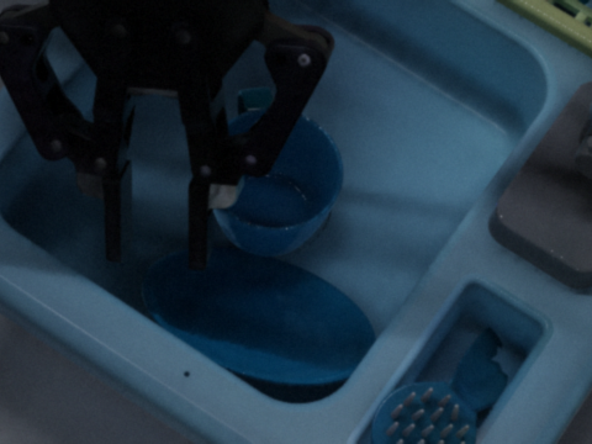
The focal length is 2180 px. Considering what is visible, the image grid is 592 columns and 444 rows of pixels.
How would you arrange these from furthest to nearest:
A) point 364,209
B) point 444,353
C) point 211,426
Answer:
point 364,209
point 444,353
point 211,426

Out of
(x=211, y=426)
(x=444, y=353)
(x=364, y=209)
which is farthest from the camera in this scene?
(x=364, y=209)

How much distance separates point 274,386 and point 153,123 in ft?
0.440

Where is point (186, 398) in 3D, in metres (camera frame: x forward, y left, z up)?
(0.843, 0.042, -0.068)

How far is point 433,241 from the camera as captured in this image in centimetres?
94.8

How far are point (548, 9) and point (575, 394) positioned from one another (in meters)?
0.173

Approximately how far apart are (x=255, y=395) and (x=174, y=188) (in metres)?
0.137

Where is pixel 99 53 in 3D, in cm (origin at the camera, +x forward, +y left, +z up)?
(84.2, 7.6, 6.5)

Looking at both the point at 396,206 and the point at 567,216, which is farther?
the point at 396,206

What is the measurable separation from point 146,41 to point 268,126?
0.187 ft

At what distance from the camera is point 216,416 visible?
841 mm

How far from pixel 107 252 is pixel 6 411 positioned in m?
0.104

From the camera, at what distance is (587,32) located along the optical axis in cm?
92.5

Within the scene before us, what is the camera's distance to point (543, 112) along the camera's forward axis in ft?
3.002

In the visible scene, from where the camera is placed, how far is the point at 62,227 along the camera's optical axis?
36.79 inches

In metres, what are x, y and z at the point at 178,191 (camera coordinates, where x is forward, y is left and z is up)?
(0.949, 0.051, 0.013)

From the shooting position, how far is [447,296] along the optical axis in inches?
34.35

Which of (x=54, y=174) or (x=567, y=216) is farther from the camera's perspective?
(x=54, y=174)

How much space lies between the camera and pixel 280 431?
840 millimetres

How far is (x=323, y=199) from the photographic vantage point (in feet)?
3.069

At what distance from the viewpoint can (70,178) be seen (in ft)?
3.101

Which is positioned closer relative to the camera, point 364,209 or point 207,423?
point 207,423

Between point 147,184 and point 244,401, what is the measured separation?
0.142 metres
